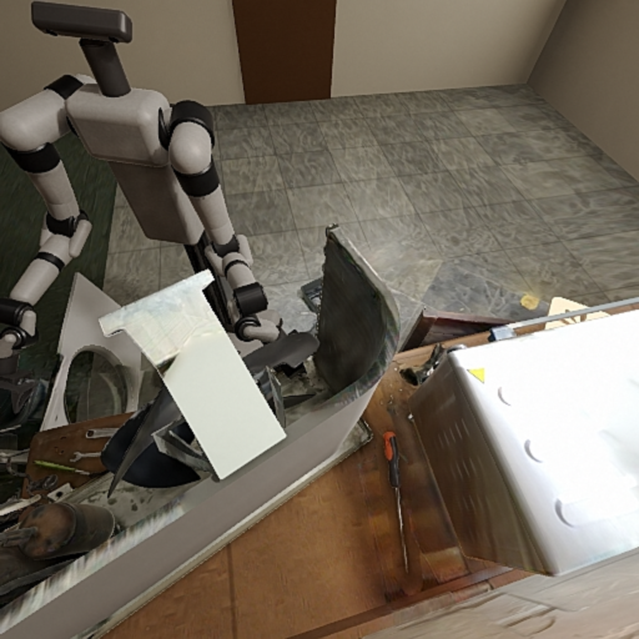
Q1. For this image, determine the depth of the silver toaster oven at [527, 414]. [metres] Answer in a sentence.
A1. Measured from the camera, the silver toaster oven at [527, 414] is 0.534m away.

Q2. From the camera, how far is the spot at pixel [392, 471] in metres? Answer in a sentence.
A2. The scene depth at the spot at pixel [392, 471] is 0.747m.

Q3. Estimate the distance between the camera and the spot at pixel [458, 556]. [metres] Answer in a sentence.
A3. The z-distance from the camera to the spot at pixel [458, 556] is 0.686m.

Q4. The spot at pixel [308, 302] is further than the camouflage cloth at [409, 377] by how much in metres? Answer in a sentence.
A4. The camera's distance to the spot at pixel [308, 302] is greater than its distance to the camouflage cloth at [409, 377] by 1.190m.

Q5. In this picture, how far from the camera is the spot at pixel [82, 315] in metres? Answer in a sentence.
A5. The distance from the camera to the spot at pixel [82, 315] is 1.501m.

